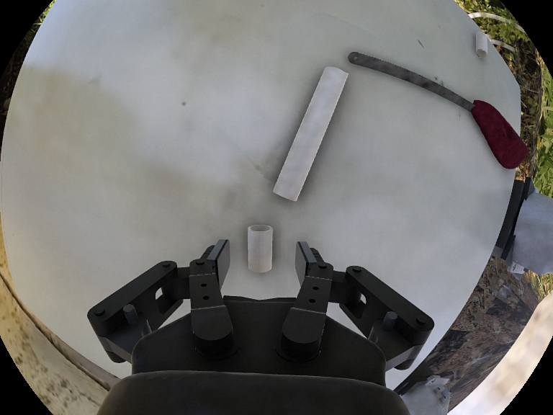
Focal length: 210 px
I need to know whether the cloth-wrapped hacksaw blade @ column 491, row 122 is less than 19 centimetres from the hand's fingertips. No.
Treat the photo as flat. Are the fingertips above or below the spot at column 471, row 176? Below.
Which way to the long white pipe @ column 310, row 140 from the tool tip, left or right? Right.
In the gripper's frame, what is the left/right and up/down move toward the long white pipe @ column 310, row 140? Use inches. 1.4 inches to the right / 3.2 inches up.
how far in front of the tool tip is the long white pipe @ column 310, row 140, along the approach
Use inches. 0.3 inches.
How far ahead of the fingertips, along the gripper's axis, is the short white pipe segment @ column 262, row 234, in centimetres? 0.7 centimetres.
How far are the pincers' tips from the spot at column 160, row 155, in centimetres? 11.6 centimetres.
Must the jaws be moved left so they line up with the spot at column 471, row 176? No.
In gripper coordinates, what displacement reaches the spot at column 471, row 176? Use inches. 10.0 inches to the right / 2.6 inches up / 1.3 inches forward.
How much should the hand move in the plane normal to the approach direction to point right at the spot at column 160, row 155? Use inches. 3.4 inches to the left / 2.9 inches up.
